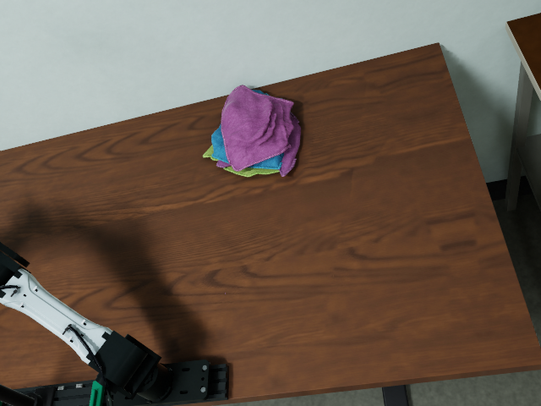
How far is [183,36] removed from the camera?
1.26 m

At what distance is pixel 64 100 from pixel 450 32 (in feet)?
3.33

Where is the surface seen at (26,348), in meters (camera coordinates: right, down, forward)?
(-0.529, 0.316, 1.131)

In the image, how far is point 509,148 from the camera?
63.67 inches

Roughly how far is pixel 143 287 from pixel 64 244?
0.919ft

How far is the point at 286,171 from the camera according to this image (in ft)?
3.85

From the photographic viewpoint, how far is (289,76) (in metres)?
1.36

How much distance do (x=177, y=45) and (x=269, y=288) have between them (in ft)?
2.12

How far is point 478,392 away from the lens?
4.917 ft

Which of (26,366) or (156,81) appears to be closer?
(26,366)

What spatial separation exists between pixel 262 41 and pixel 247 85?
143mm

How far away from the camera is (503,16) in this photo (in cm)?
123.1

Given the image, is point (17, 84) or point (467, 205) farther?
point (17, 84)

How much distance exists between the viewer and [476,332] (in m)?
0.88

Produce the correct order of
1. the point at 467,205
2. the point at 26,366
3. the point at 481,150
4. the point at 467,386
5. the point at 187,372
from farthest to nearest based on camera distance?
the point at 481,150
the point at 467,386
the point at 26,366
the point at 467,205
the point at 187,372

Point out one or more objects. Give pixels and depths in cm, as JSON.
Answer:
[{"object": "purple cloth", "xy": [254, 131], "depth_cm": 120.5}]

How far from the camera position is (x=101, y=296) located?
3.775 ft

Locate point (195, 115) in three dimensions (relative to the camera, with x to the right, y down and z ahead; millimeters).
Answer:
(-201, -235, 1399)
